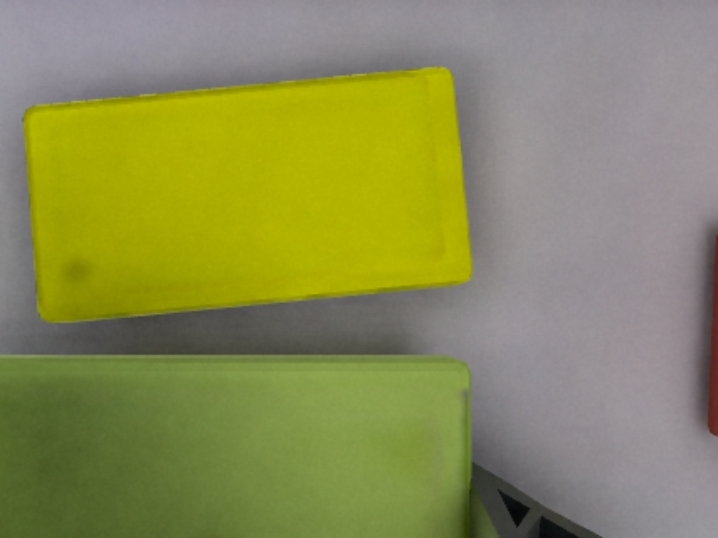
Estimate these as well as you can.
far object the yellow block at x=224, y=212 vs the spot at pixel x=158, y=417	the yellow block at x=224, y=212
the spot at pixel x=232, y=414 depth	11.4 centimetres
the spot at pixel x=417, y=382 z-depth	11.5 centimetres
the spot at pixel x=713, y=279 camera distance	15.3 centimetres
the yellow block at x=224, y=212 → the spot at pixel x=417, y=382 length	4.1 centimetres
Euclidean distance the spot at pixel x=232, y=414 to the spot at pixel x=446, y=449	2.4 centimetres
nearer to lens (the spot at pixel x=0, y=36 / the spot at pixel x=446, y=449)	the spot at pixel x=446, y=449
